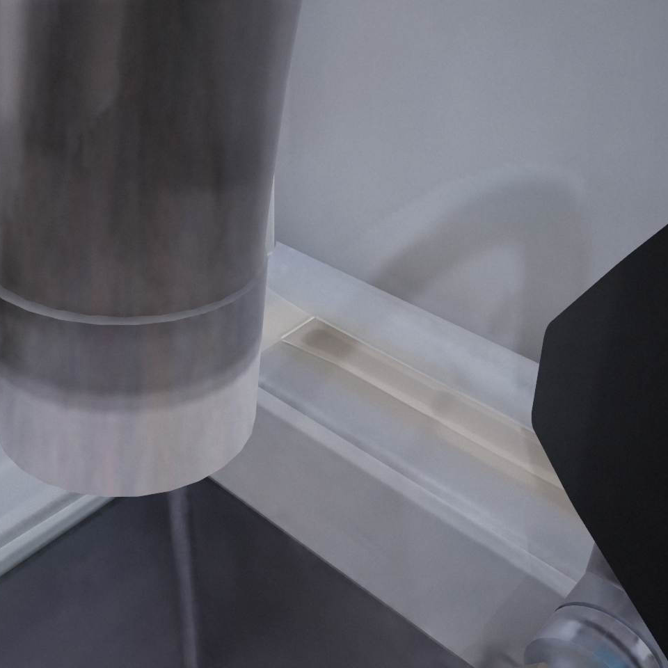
Distance between end-effector fingertips and pixel (x=98, y=497)? 0.356 meters
my fingertips and pixel (x=319, y=474), less than 0.2 meters apart? Answer yes or no. No
How far do the fingertips need to slide left or right to match up with pixel (x=58, y=560)? Left: 0.097 meters
